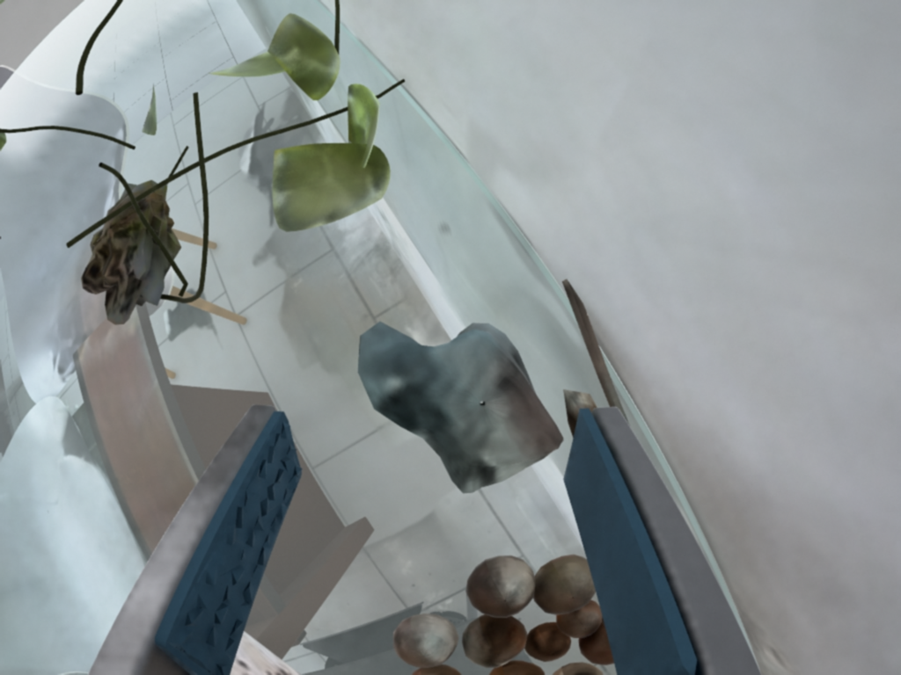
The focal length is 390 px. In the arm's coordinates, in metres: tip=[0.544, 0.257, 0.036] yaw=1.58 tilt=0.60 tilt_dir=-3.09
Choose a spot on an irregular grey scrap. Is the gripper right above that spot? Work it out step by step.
Irregular grey scrap: pixel (480, 360)
Where the gripper would land: (442, 432)
Error right in the picture ≈ 0.012 m
Error up in the picture ≈ 0.023 m
Picture right, in the arm's axes = (cos(yaw), sin(yaw)) = (cos(1.58), sin(1.58)) = (-0.009, 1.000)
Picture up, in the arm's axes = (-sin(yaw), cos(yaw)) = (-1.000, -0.009)
Move = error right × picture right + error up × picture up = 0.012 × (-0.009, 1.000) + 0.023 × (-1.000, -0.009) = (-0.023, 0.012) m
Goal = tip + move = (0.544, 0.257) + (-0.023, 0.012) = (0.521, 0.269) m
Length of the move = √((-0.023)² + 0.012²) = 0.026 m
Lined up (within 0.02 m)? 0.026 ≥ 0.02, so no
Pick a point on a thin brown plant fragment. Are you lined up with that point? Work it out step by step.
Thin brown plant fragment: pixel (588, 329)
Where the gripper would land: (442, 432)
Error right in the picture ≈ 0.050 m
Error up in the picture ≈ 0.035 m
Picture right, in the arm's axes = (cos(yaw), sin(yaw)) = (cos(1.58), sin(1.58)) = (-0.009, 1.000)
Picture up, in the arm's axes = (-sin(yaw), cos(yaw)) = (-1.000, -0.009)
Move = error right × picture right + error up × picture up = 0.050 × (-0.009, 1.000) + 0.035 × (-1.000, -0.009) = (-0.035, 0.050) m
Goal = tip + move = (0.544, 0.257) + (-0.035, 0.050) = (0.509, 0.307) m
Length of the move = √((-0.035)² + 0.050²) = 0.061 m
Lined up (within 0.02 m)? 0.061 ≥ 0.02, so no
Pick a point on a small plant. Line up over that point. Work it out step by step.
Small plant: pixel (322, 187)
Where the gripper would land: (442, 432)
Error right in the picture ≈ -0.048 m
Error up in the picture ≈ 0.092 m
Picture right, in the arm's axes = (cos(yaw), sin(yaw)) = (cos(1.58), sin(1.58)) = (-0.009, 1.000)
Picture up, in the arm's axes = (-sin(yaw), cos(yaw)) = (-1.000, -0.009)
Move = error right × picture right + error up × picture up = -0.048 × (-0.009, 1.000) + 0.092 × (-1.000, -0.009) = (-0.092, -0.049) m
Goal = tip + move = (0.544, 0.257) + (-0.092, -0.049) = (0.452, 0.208) m
Length of the move = √((-0.092)² + (-0.049)²) = 0.104 m
Already lined up (within 0.02 m)? 0.104 ≥ 0.02, so no
